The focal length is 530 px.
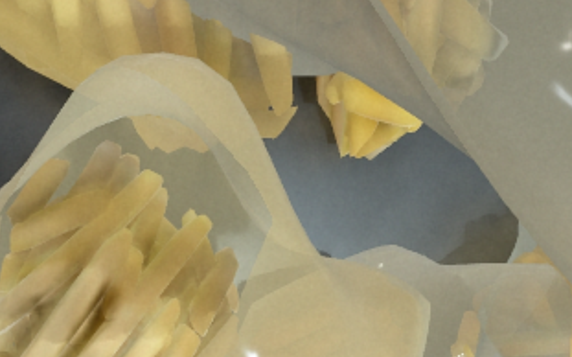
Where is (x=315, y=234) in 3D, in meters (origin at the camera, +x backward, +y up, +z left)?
(-0.201, -0.022, -0.009)

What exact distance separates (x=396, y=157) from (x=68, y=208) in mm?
123

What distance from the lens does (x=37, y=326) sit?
136 mm

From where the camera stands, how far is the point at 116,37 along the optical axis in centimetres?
13.0

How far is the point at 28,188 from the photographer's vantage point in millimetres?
131

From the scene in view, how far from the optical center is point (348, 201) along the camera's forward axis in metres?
0.20

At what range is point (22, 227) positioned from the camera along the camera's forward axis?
0.13 meters

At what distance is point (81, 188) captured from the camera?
0.14 m

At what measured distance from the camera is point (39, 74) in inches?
6.49

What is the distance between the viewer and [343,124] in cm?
17.8

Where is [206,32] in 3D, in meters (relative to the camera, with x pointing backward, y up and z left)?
(-0.140, 0.036, 0.022)

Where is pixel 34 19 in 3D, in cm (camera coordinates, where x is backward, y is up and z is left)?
(-12.7, 3.9, 6.2)

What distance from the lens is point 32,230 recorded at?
5.09 inches
